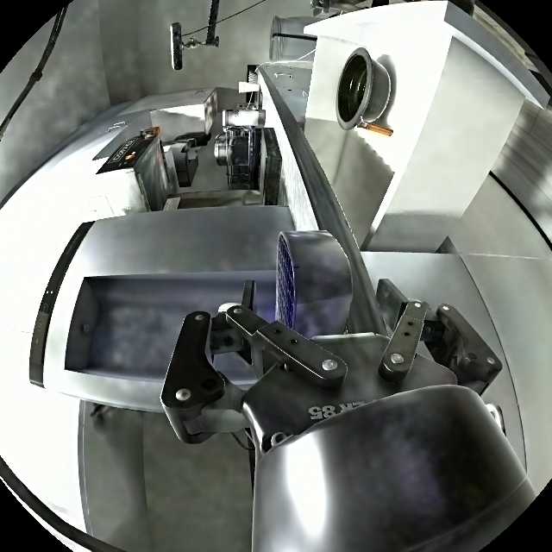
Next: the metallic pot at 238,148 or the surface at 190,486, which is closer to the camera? the surface at 190,486
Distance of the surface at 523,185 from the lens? 17.2in
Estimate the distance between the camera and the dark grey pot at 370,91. 11.1in
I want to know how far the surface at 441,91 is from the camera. 4.6in
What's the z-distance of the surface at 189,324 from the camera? 4.0in
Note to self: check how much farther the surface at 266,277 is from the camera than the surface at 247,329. 8.0in
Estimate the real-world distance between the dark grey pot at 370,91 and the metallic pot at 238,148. 32.0in
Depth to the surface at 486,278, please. 9.4in
